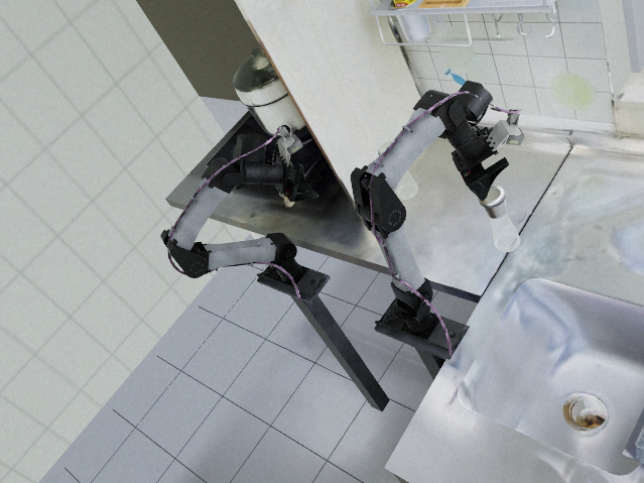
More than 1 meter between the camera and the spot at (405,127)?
Yes.
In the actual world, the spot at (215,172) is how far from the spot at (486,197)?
0.65 meters.
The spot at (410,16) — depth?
1.66 meters.
